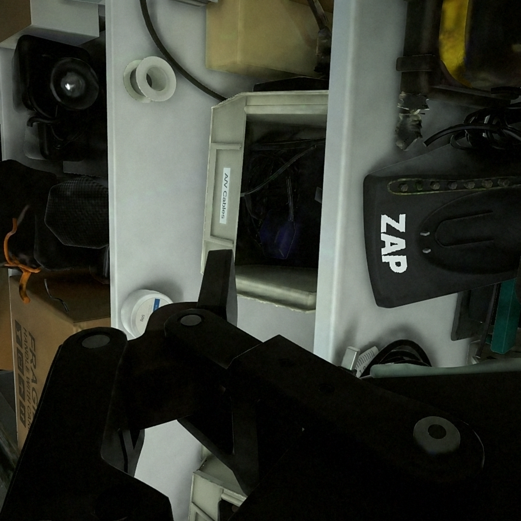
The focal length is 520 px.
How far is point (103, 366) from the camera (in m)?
0.096
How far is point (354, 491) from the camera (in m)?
0.072
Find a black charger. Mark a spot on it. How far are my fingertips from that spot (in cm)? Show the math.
Where the fingertips would meet: pixel (366, 254), depth ~ 16.9 cm
Black charger: pixel (450, 191), depth ~ 29.6 cm
Ahead = object depth - fingertip depth = 29.6 - 16.9 = 12.7 cm
Right of the fingertips ~ 7.3 cm
Down from the fingertips ~ -3.7 cm
Total distance = sqrt(ahead**2 + right**2 + down**2) = sqrt(12.7**2 + 7.3**2 + (-3.7)**2) = 15.1 cm
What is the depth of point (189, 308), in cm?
12.3
